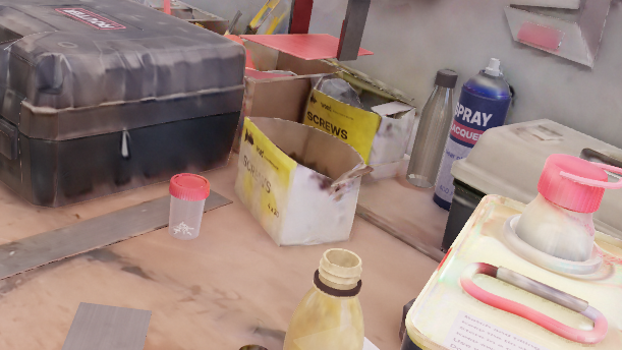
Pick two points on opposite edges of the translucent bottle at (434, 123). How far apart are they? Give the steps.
True size ≈ 17.2 cm
Edge pixels: (418, 188), (448, 70)
Size in pixels = sqrt((448 - 418)^2 + (188 - 70)^2) = 122 px
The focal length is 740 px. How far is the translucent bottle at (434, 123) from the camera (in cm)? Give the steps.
Distance = focal length * true size / size in pixels = 740 * 17.2 / 122 = 104.3 cm
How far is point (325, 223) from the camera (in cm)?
84.4
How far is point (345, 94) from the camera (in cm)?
108.0
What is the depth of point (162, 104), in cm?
88.0
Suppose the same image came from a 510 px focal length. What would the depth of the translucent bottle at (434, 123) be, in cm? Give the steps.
Distance = focal length * true size / size in pixels = 510 * 17.2 / 122 = 71.9 cm
